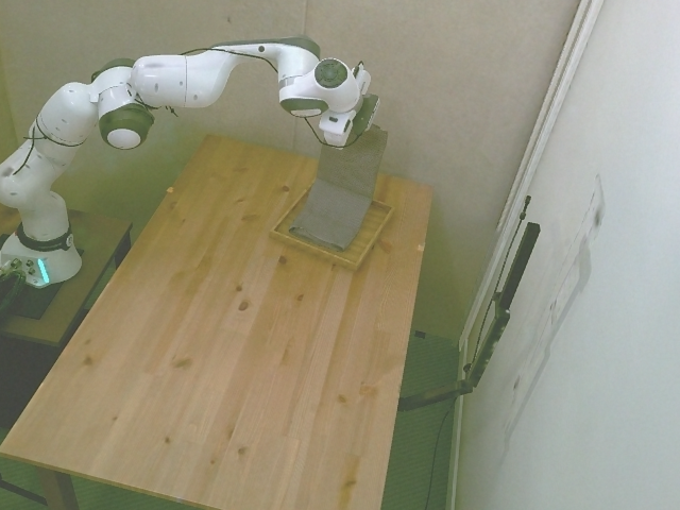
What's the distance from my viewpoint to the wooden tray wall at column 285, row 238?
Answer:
183 centimeters
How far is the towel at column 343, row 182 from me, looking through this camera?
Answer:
191 centimeters
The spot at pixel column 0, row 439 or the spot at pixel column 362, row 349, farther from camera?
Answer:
the spot at pixel column 0, row 439
